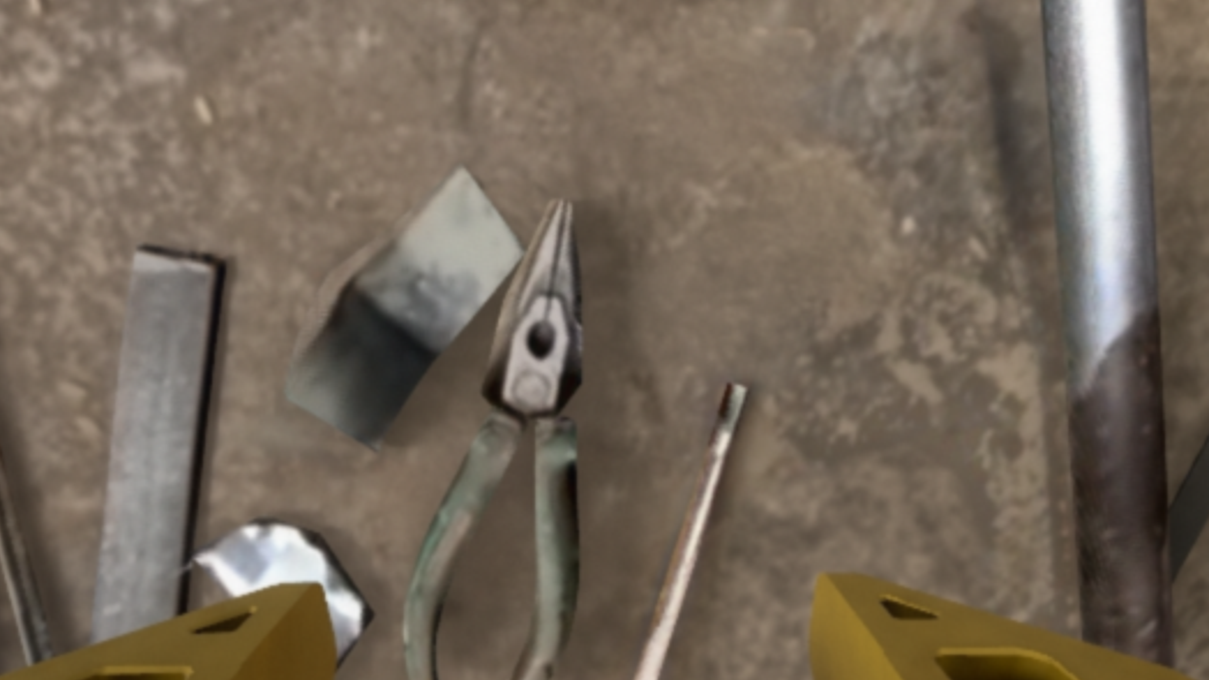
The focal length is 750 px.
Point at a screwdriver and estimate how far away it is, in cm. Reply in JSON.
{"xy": [711, 473], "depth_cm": 24.3}
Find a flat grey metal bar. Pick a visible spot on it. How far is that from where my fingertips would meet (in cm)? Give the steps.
Where the fingertips would meet: pixel (572, 601), depth ≈ 9.4 cm
Flat grey metal bar: pixel (162, 376), depth ≈ 24.0 cm
Ahead = object depth - fingertip depth = 24.0 - 9.4 = 14.6 cm
Right of the fingertips ≈ -13.6 cm
Down from the fingertips ≈ -2.0 cm
Straight-line distance = √(ahead² + right² + down²) = √(14.6² + (-13.6)² + (-2.0)²) = 20.1 cm
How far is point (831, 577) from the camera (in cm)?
8.8
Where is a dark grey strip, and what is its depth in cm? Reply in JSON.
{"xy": [1198, 505], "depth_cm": 25.0}
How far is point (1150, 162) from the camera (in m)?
0.21
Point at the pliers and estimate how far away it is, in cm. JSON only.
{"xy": [545, 296], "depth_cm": 22.8}
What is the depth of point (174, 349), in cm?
24.0
